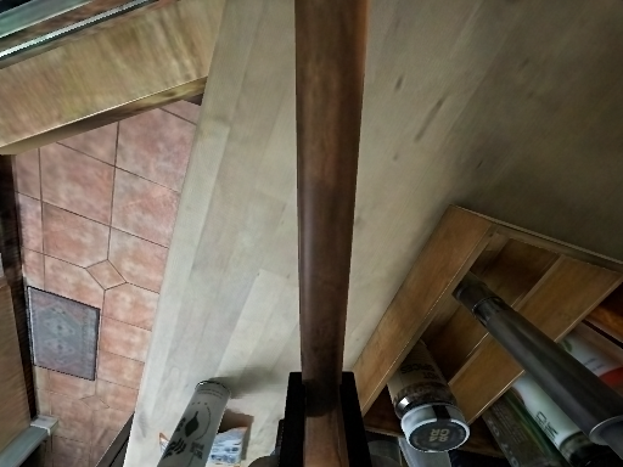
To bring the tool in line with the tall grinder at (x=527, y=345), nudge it right.
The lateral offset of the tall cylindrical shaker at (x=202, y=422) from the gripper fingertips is 13.7cm to the left.
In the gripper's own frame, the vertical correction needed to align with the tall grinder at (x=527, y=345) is 1.4cm down.
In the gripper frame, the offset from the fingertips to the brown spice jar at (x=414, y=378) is 9.2cm to the right, 10.3cm down and 6.8cm forward.
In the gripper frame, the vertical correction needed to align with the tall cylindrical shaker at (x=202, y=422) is 21.2cm down.
